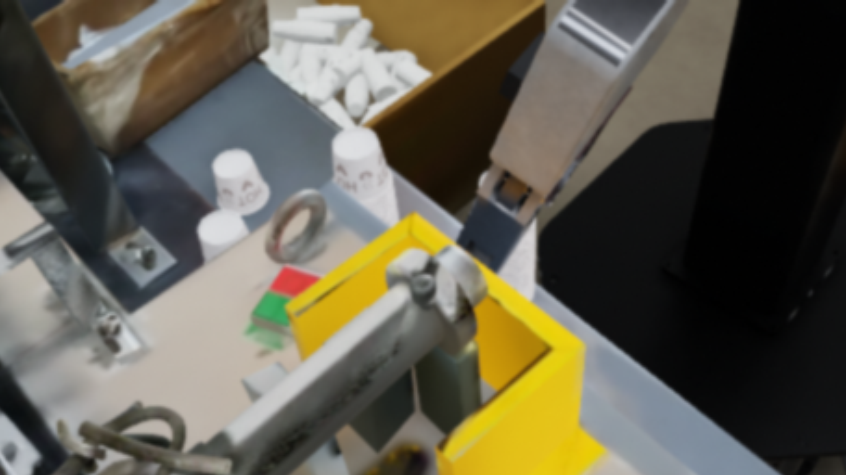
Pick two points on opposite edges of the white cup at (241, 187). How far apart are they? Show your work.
Actual size ≈ 5.8 cm
Edges: (236, 150), (245, 215)
Size in the image = sqrt((245 - 236)^2 + (215 - 150)^2) = 66 px
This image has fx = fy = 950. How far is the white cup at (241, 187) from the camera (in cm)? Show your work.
Distance from the camera = focal length * actual size / size in the image = 950 * 5.8 / 66 = 83.5 cm
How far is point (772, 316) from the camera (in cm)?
123.2
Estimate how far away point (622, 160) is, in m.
1.433
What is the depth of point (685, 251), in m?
1.270
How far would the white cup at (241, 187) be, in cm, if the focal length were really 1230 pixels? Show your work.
Distance from the camera = focal length * actual size / size in the image = 1230 * 5.8 / 66 = 108.1 cm
